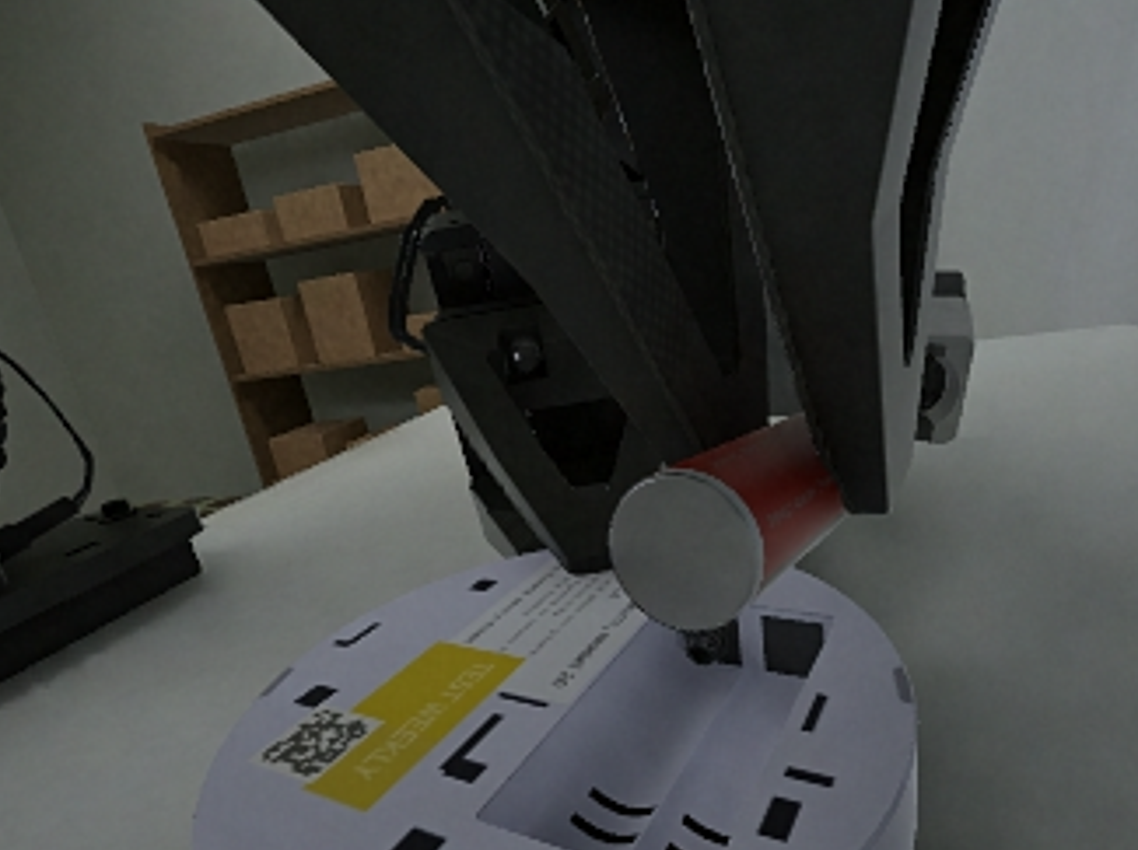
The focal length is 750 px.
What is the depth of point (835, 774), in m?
0.084
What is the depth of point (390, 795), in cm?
9.0
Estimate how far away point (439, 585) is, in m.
0.143
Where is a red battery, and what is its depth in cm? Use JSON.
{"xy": [670, 561], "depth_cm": 6.3}
